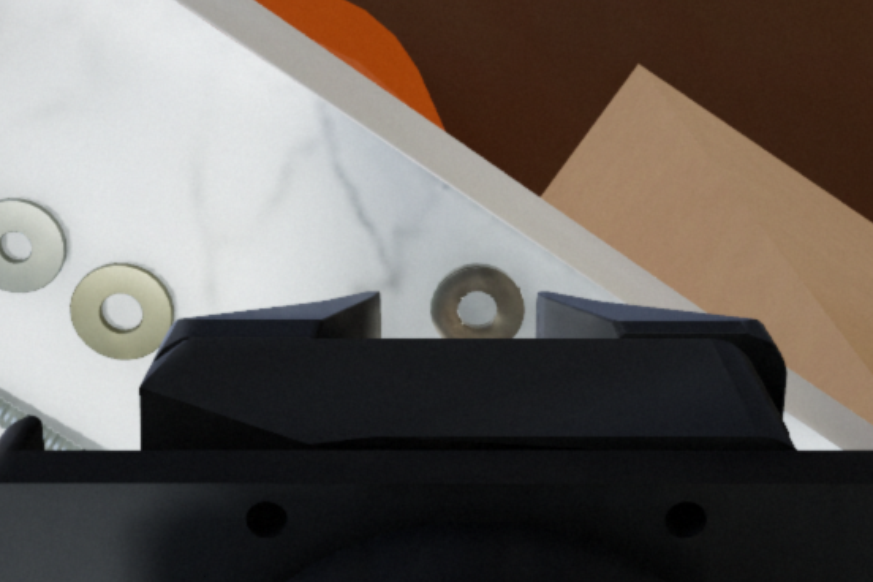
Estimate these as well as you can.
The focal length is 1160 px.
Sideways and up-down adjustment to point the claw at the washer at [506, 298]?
right: 0.9 centimetres, then up: 0.3 centimetres
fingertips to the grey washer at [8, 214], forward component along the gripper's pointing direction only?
around 0.7 centimetres
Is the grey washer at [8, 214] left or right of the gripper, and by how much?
left: 8.5 centimetres
